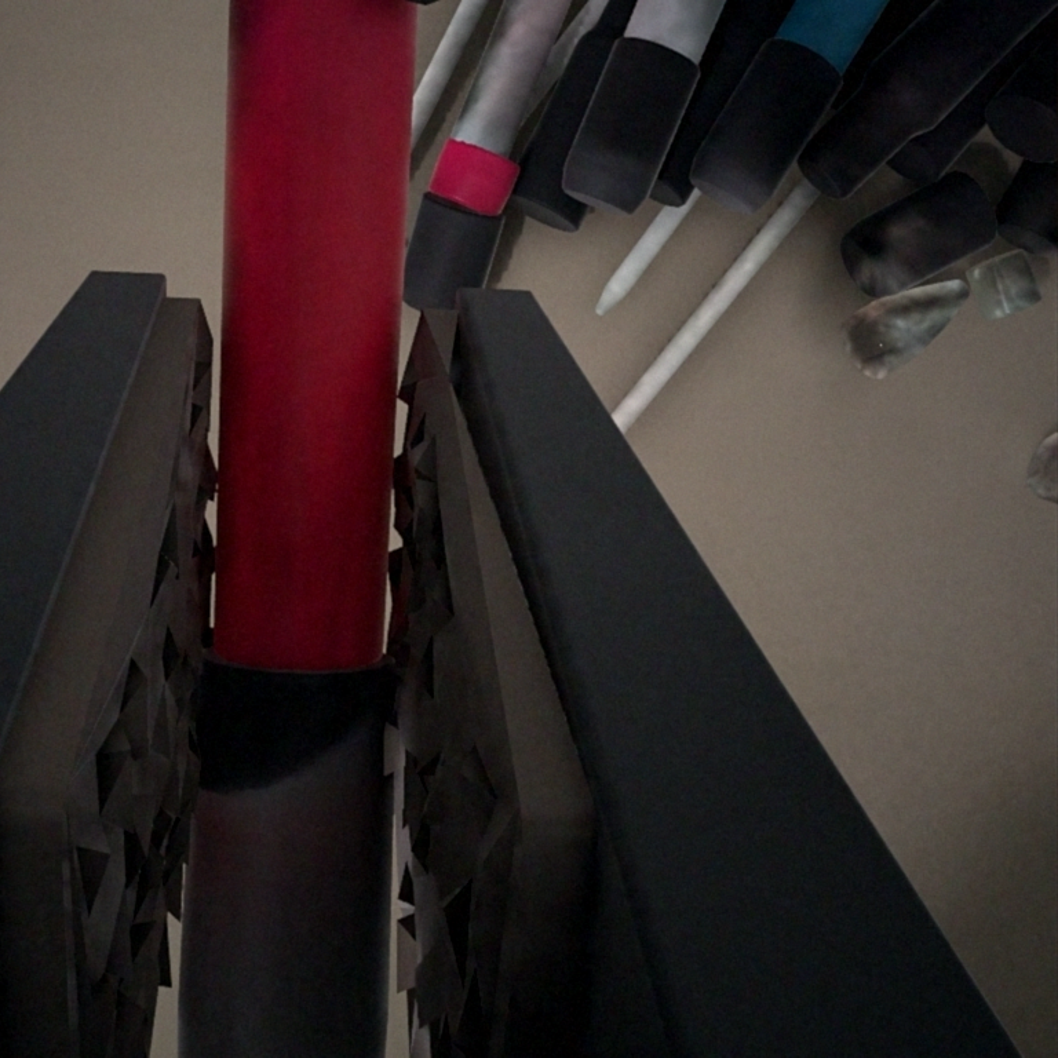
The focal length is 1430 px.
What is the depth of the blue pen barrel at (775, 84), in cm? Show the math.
Actual size ≈ 1.1 cm
Opposite edges: (748, 67), (823, 114)
Apparent size = √((823 - 748)² + (114 - 67)²) = 89 px
Depth = focal length × actual size / apparent size = 1430 × 1.1 / 89 = 17.7 cm
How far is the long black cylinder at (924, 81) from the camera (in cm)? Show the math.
Actual size ≈ 1.1 cm
Opposite edges: (888, 45), (951, 109)
Apparent size = √((951 - 888)² + (109 - 45)²) = 90 px
Depth = focal length × actual size / apparent size = 1430 × 1.1 / 90 = 17.5 cm
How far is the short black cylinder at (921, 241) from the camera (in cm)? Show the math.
Actual size ≈ 1.1 cm
Opposite edges: (898, 198), (938, 272)
Apparent size = √((938 - 898)² + (272 - 198)²) = 84 px
Depth = focal length × actual size / apparent size = 1430 × 1.1 / 84 = 18.7 cm
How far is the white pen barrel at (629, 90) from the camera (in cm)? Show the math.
Actual size ≈ 1.1 cm
Opposite edges: (599, 78), (683, 113)
Apparent size = √((683 - 599)² + (113 - 78)²) = 91 px
Depth = focal length × actual size / apparent size = 1430 × 1.1 / 91 = 17.3 cm
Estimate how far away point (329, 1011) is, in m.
0.076
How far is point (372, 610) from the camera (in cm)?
7.7
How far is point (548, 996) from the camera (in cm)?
3.7
